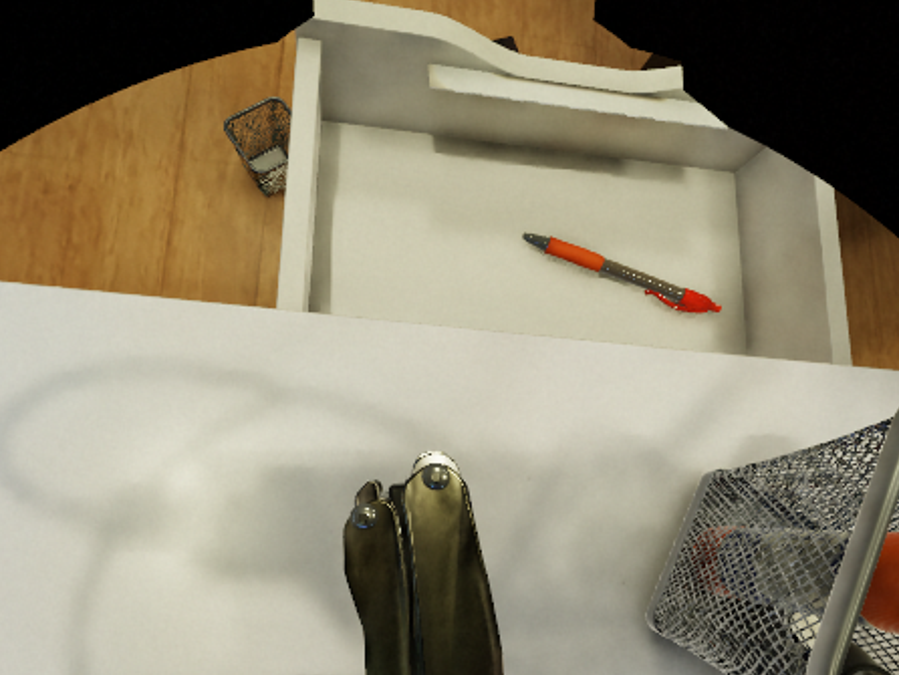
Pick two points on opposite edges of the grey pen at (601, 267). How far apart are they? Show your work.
Real size ≈ 14.2 cm
Edge pixels: (522, 236), (716, 312)
Apparent size = sqrt((716 - 522)^2 + (312 - 236)^2) = 208 px
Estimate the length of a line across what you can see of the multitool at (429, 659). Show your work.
Real size ≈ 3.3 cm
Edge pixels: (365, 666), (501, 652)
Apparent size = sqrt((501 - 365)^2 + (666 - 652)^2) = 137 px
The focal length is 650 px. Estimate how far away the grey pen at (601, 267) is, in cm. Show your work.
Distance from the camera = focal length * real size / apparent size = 650 * 14.2 / 208 = 44.4 cm
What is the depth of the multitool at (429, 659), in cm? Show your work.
Distance from the camera = focal length * real size / apparent size = 650 * 3.3 / 137 = 15.7 cm
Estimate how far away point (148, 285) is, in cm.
96.1
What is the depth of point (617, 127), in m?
0.42
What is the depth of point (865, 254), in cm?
120.9
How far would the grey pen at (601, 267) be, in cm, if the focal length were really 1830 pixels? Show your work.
Distance from the camera = focal length * real size / apparent size = 1830 * 14.2 / 208 = 124.9 cm
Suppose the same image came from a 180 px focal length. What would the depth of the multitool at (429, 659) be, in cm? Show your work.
Distance from the camera = focal length * real size / apparent size = 180 * 3.3 / 137 = 4.3 cm
